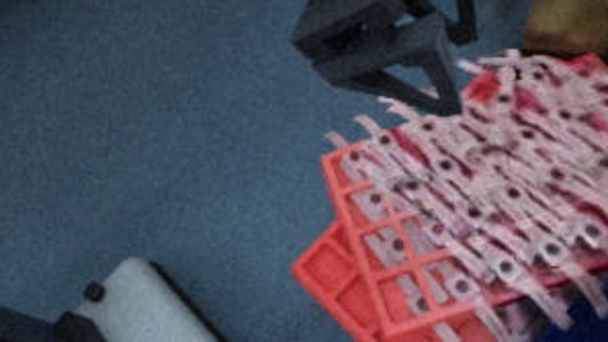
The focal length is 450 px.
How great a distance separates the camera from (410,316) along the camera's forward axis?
66.1cm

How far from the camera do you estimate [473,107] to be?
78.8 centimetres

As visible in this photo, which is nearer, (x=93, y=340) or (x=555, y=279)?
(x=555, y=279)

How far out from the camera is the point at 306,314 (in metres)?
1.10

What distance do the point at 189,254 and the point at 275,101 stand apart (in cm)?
55.9

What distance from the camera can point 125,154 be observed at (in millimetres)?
1519

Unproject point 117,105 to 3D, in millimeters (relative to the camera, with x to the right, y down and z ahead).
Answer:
(-712, -253, 1659)

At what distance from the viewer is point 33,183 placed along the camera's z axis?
1562 mm

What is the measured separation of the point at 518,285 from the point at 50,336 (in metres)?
0.82

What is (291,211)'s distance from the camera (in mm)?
1247

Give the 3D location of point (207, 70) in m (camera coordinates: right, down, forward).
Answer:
(-0.363, -0.375, 1.629)

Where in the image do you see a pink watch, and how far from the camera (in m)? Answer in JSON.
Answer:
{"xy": [592, 232], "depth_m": 0.644}

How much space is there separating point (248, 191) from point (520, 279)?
0.82 m

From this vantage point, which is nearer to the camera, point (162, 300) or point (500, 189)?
point (500, 189)

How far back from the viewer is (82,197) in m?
1.47

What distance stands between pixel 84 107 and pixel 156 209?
0.64 metres

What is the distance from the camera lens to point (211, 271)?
1216 millimetres
